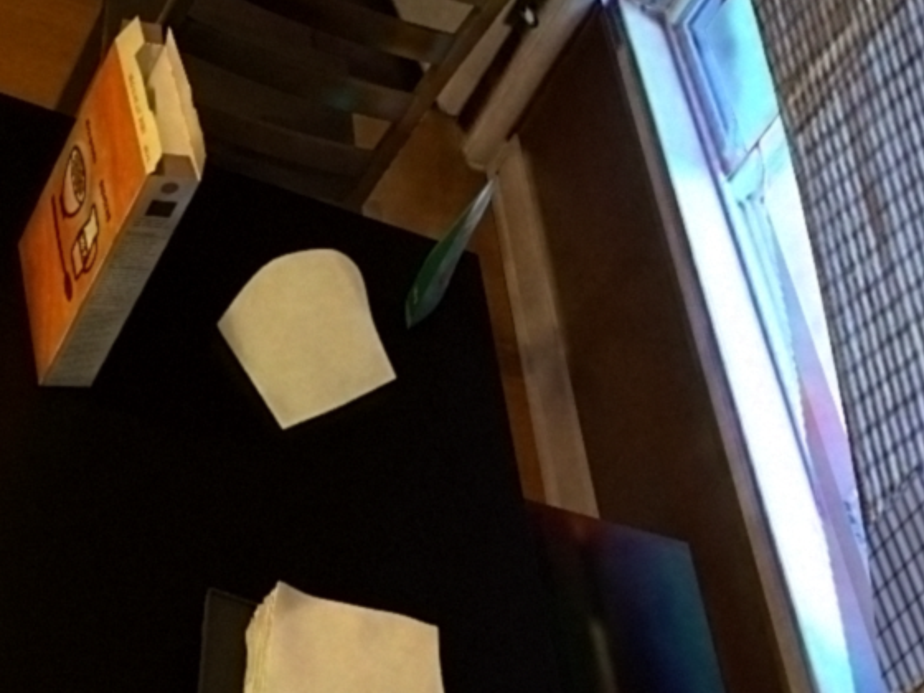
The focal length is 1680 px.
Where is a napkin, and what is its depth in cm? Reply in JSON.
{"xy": [291, 357], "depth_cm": 181.5}
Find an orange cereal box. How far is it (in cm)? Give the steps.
Position in the image: (117, 231)
Endpoints: (36, 368), (180, 61)
Size in pixels = sqrt((180 - 36)**2 + (368 - 61)**2) = 339 px
Real size ~ 33.5 cm
Depth = focal length * real size / size in pixels = 1680 * 33.5 / 339 = 166.0 cm
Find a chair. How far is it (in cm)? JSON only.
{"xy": [246, 122], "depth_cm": 242.4}
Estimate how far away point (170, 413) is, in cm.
169.0
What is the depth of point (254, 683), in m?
1.416
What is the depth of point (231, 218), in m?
1.969
